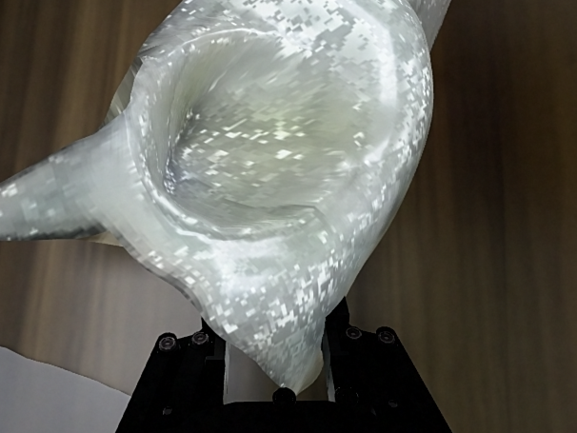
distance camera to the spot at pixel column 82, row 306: 0.30 m
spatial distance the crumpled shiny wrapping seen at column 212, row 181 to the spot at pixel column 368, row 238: 0.06 m
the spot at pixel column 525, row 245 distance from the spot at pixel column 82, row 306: 0.28 m
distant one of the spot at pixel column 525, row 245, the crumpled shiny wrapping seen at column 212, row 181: The spot at pixel column 525, row 245
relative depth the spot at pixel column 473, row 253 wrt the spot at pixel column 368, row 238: 0.15 m
